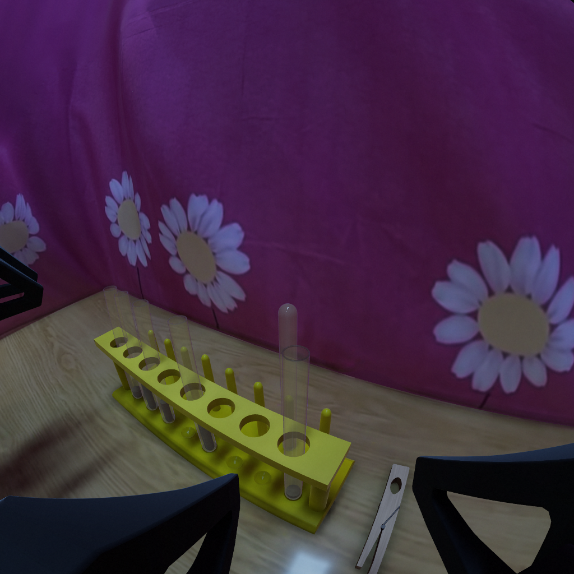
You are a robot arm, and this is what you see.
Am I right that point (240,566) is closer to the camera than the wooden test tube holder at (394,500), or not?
yes

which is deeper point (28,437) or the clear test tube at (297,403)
point (28,437)

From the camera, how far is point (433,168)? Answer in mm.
225 mm

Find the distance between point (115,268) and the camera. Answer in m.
0.605 m

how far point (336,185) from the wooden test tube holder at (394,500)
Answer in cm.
30.7 cm

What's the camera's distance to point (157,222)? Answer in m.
0.416 m

